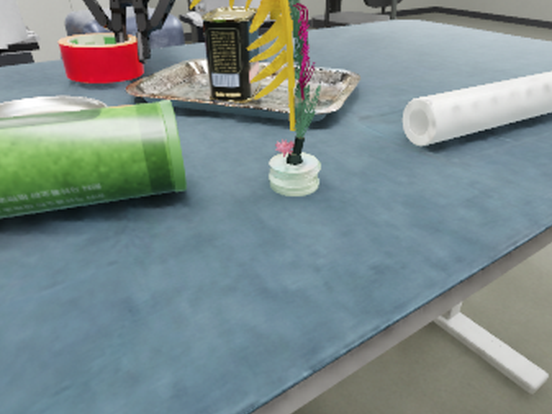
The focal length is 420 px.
The range from the camera to the yellow feather ornament at column 302, row 171 is 32 centimeters.
In terms of distance to the camera, between the red tape roll at column 87, row 63 and the green chips can at column 120, row 159 the larger belongs to the red tape roll.
The camera sees the spot at column 18, row 192 at a depth of 27 centimeters.
Comparing the spot at column 244, row 79 and the spot at column 279, row 40, the smaller distance from the camera belongs to the spot at column 279, row 40.
Measured from the camera, the spot at column 459, row 326 is 109 centimeters away.
Between the spot at column 45, row 205 and the spot at column 92, row 48, the nearer to the camera turns out to be the spot at column 45, row 205.
In this image, the depth of the spot at column 167, row 7 is roughly 59 centimeters.
